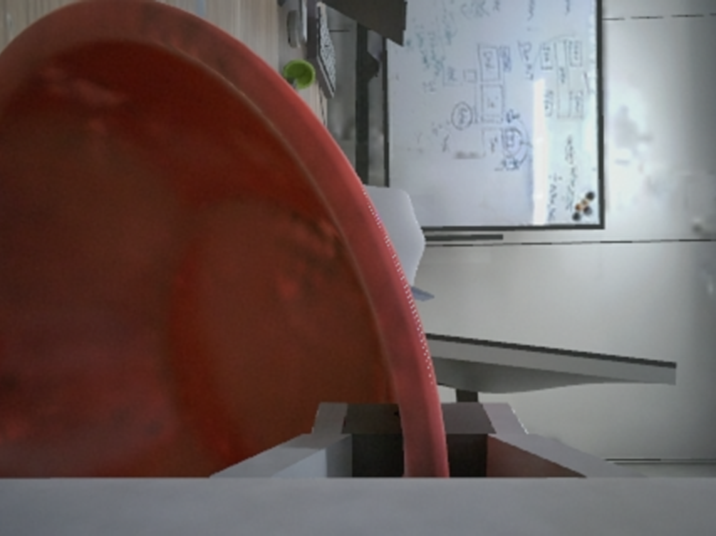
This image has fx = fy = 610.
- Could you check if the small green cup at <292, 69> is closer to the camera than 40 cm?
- nope
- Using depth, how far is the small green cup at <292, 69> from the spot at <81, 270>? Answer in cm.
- ~81 cm
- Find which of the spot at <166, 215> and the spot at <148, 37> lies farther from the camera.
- the spot at <166, 215>
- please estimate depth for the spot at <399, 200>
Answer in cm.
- ~194 cm
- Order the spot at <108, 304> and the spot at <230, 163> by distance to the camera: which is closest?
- the spot at <230, 163>
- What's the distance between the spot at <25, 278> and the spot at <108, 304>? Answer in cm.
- ~2 cm
